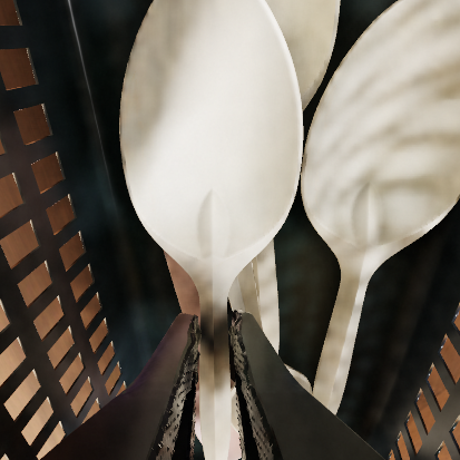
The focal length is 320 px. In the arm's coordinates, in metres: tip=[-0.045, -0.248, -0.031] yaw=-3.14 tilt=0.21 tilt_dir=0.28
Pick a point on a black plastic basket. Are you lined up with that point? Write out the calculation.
Black plastic basket: at (130, 277)
Where the gripper would land: (222, 294)
Gap right in the image ≈ -0.038 m
Gap up in the image ≈ -0.006 m (as if seen from straight overhead; perspective puts the point's pixel above the landing spot)
Image right, in the arm's axes = (cos(yaw), sin(yaw)) = (cos(-3.14), sin(-3.14)) = (-1.000, -0.002)
Image up, in the arm's axes = (-sin(yaw), cos(yaw)) = (0.002, -1.000)
Move = gap right × image right + gap up × image up = -0.038 × (-1.000, -0.002) + (-0.006) × (0.002, -1.000) = (0.038, 0.006) m
New position = tip + move = (-0.045, -0.248) + (0.038, 0.006) = (-0.007, -0.242) m
Distance to move = √(0.038² + 0.006²) = 0.038 m
Lined up (within 0.02 m)? 0.038 ≥ 0.02, so no
